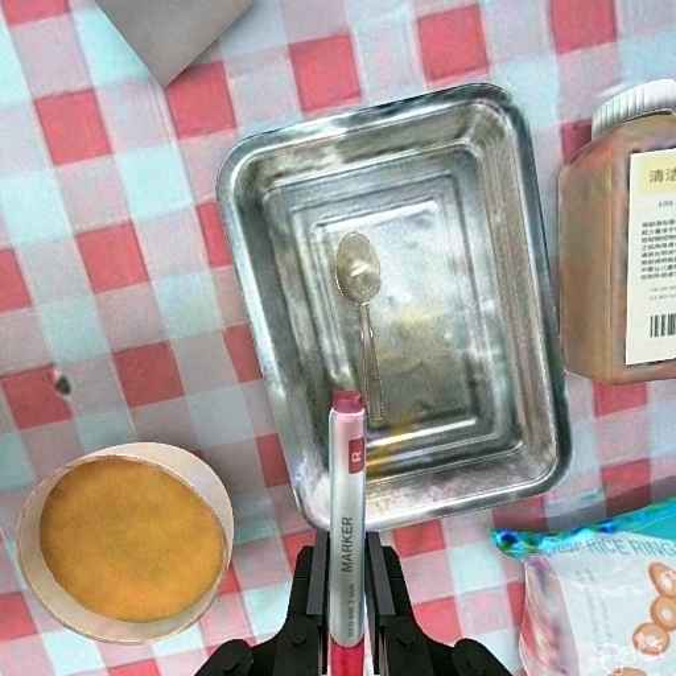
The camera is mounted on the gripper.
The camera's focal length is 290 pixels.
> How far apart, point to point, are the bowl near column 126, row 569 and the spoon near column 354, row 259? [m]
0.237
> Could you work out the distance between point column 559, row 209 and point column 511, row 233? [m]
0.044
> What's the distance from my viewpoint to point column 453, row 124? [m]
0.170
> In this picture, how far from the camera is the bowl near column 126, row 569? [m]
0.172
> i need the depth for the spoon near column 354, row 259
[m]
0.190
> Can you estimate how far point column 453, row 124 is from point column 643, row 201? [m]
0.110
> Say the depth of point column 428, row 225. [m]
0.189
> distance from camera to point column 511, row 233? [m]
0.177
